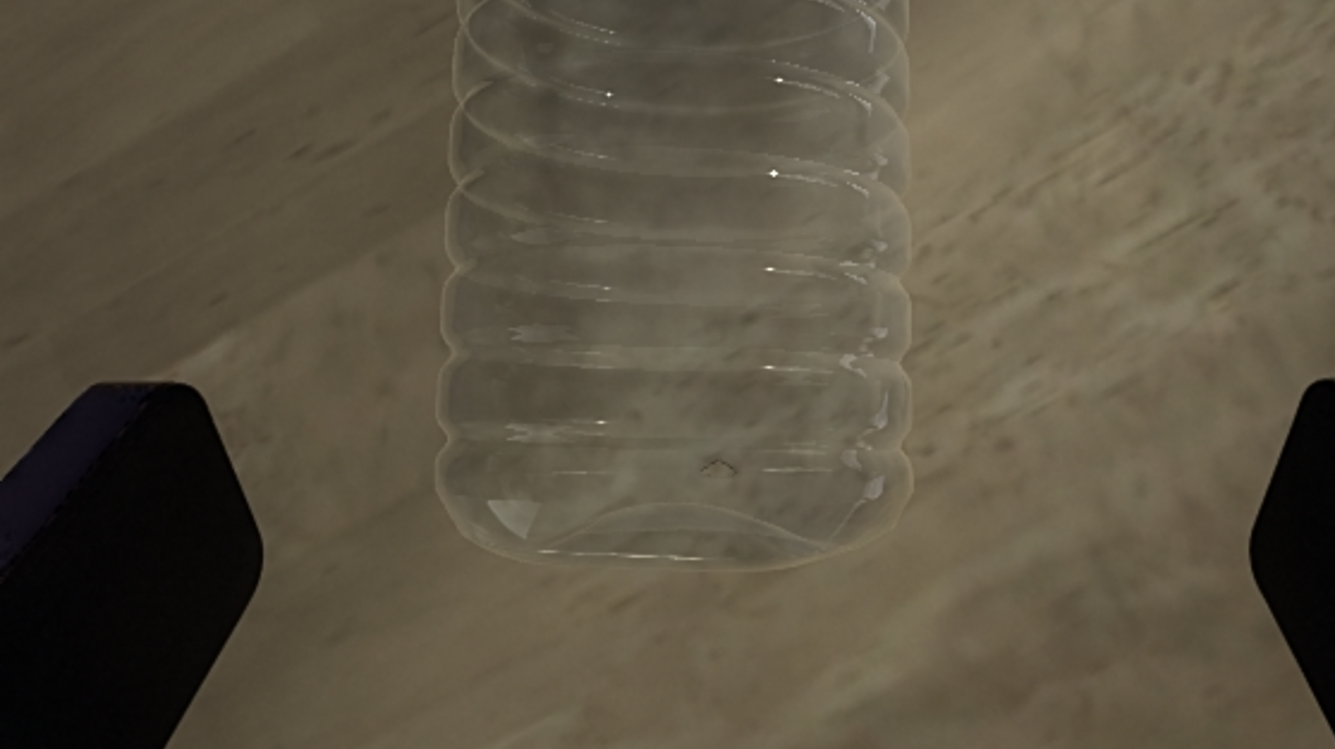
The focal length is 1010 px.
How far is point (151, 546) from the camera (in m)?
0.07
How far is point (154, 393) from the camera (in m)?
0.07
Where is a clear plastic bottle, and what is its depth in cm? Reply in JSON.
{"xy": [711, 400], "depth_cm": 10.6}
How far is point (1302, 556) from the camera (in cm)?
7.8
